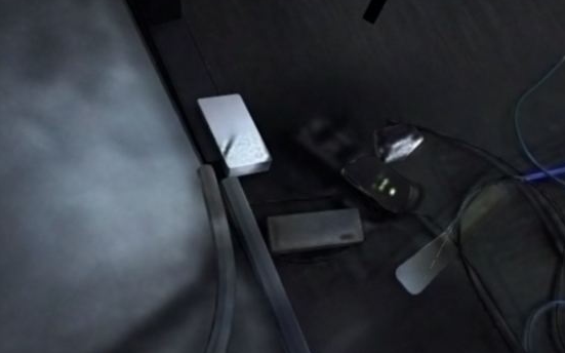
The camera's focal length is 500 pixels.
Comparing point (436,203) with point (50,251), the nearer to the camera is point (50,251).
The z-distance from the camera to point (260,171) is 92.6 centimetres.
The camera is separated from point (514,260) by 94.0 centimetres.
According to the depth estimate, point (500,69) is 109.0 centimetres from the camera.
